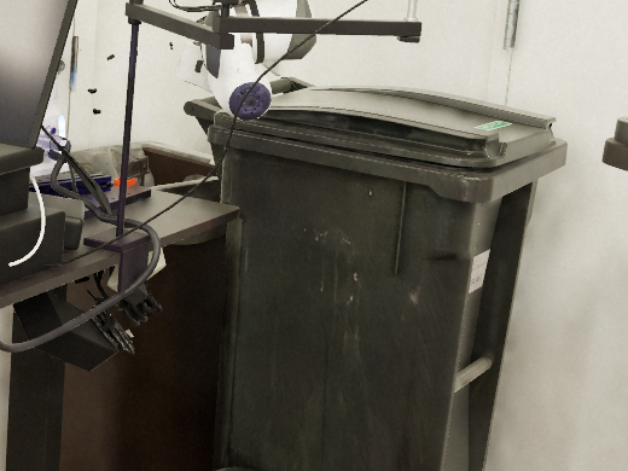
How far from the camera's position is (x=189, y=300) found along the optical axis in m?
3.59

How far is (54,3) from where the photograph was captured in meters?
2.56

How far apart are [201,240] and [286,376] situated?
0.37m

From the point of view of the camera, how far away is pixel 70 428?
359.8 cm

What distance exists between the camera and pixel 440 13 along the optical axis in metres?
3.83

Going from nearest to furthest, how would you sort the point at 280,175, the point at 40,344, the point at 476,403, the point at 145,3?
the point at 40,344, the point at 280,175, the point at 476,403, the point at 145,3

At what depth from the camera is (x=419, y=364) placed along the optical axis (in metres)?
3.23

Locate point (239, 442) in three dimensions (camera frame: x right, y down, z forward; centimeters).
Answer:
(-13.6, 38.1, 341.4)

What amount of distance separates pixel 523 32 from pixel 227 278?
77.6 centimetres

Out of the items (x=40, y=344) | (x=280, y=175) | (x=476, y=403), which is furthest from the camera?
(x=476, y=403)

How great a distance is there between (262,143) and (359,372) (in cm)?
43.8

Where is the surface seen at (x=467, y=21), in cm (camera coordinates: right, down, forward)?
(31.2, -43.4, 377.0)

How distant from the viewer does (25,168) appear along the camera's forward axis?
2.54 metres

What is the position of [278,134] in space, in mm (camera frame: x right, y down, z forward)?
(-62, -175, 3231)

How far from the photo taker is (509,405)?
3.76 m

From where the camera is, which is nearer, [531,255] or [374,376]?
[374,376]

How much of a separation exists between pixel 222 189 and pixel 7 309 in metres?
0.67

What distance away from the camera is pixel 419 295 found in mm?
3191

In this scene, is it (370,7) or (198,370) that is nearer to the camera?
(198,370)

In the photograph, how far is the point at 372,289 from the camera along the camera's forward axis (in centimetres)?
322.7

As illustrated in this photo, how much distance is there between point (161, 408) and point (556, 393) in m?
0.77

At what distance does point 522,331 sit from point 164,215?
103.2 centimetres

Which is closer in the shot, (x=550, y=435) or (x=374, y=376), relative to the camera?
(x=374, y=376)
